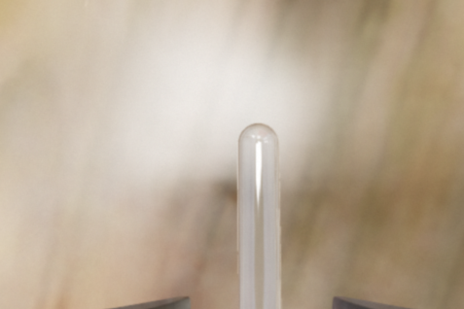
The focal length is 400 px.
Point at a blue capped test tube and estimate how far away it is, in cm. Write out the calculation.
Location: (256, 281)
Endpoints: (238, 260), (280, 259)
Span in pixels = √((280 − 238)² + (260 − 259)²) = 42 px
Physical span ≈ 1.1 cm
Depth = focal length × physical span ÷ span in pixels = 400 × 1.1 ÷ 42 = 10.5 cm
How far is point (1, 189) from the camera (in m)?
0.12
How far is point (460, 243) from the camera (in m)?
0.12
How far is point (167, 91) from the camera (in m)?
0.12
